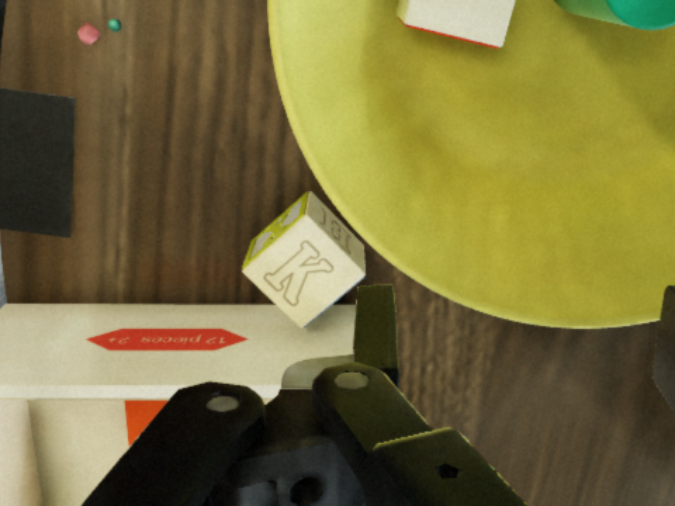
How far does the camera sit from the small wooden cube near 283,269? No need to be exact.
27 cm, roughly.

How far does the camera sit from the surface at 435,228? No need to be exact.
24 cm, roughly.

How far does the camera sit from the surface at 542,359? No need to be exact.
31 cm, roughly.

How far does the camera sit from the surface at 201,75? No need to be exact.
27 cm, roughly.

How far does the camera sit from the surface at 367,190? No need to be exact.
23 cm, roughly.

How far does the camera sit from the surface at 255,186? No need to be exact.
29 cm, roughly.

